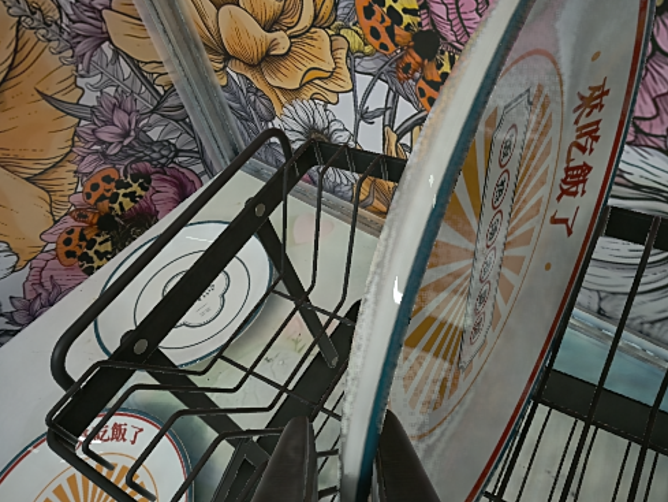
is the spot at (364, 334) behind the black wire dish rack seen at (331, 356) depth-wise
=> nope
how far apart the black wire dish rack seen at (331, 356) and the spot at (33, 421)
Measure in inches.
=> 12.6 inches
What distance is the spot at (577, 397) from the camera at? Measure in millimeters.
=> 382 millimeters
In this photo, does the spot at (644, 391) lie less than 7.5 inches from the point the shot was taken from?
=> nope
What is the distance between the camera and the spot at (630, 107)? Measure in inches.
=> 8.1 inches
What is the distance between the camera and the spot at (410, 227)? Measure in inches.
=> 2.8 inches
